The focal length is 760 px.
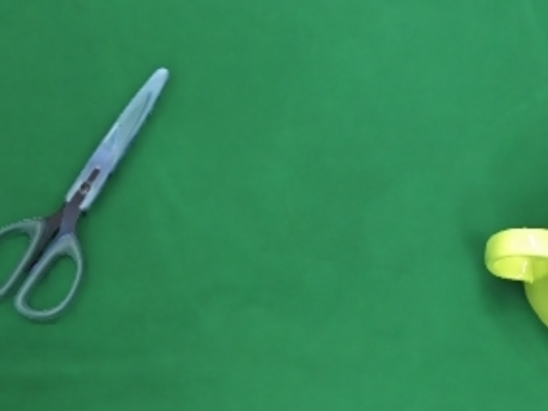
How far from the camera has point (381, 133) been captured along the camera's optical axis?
1.731 ft

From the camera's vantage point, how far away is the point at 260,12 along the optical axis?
0.559 m

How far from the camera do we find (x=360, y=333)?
487 mm

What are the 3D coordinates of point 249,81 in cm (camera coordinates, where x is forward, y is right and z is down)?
(54.2, -1.5, -8.5)

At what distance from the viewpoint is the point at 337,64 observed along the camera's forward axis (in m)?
0.546

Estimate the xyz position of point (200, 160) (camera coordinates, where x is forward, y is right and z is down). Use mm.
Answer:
(526, -46, -30)

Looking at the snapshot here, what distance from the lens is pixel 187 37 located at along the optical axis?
1.816ft

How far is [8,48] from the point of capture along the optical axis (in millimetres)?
551

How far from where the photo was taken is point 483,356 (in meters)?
0.479

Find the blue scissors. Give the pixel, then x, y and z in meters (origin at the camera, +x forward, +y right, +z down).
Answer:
(64, 219), at (0.510, -0.129, 0.010)

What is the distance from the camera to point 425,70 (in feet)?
1.784
